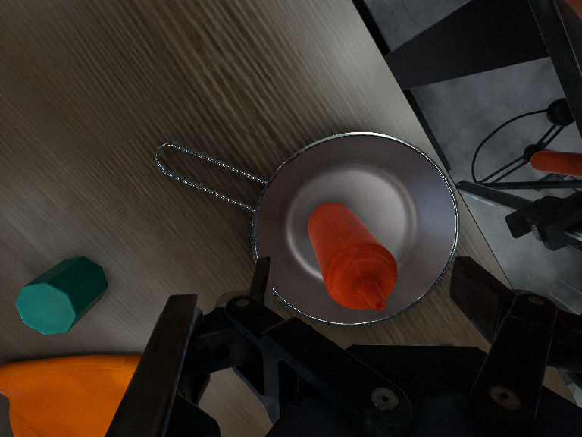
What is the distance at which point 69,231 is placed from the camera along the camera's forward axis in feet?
0.80

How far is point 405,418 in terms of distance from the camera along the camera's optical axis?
0.221 feet

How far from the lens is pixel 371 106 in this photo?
21.6cm

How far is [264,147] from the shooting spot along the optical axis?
0.738ft

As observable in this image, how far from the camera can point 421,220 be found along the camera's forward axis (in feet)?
0.77

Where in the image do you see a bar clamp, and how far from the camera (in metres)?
[538, 216], 0.259 metres

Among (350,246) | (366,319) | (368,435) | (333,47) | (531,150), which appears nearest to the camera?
(368,435)

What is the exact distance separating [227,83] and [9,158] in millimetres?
161

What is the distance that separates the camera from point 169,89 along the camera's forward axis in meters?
0.21

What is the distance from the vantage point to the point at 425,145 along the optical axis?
224 millimetres

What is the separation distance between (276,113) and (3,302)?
262 millimetres

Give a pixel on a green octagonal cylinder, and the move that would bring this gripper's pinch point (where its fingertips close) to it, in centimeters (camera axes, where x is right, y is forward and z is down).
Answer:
[76, 295], offset (-17.7, 5.0, 2.9)

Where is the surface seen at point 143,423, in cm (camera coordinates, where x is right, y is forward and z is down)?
(-3.0, 6.7, 4.1)

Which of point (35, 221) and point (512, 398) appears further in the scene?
point (35, 221)

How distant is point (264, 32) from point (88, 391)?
0.30 metres

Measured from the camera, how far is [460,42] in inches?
16.01

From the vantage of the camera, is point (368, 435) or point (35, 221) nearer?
point (368, 435)

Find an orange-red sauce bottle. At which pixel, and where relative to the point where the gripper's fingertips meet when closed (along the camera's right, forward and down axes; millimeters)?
[349, 284], offset (-8, -23, 7)

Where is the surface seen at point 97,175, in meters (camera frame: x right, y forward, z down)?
(-0.135, 0.231, -0.030)
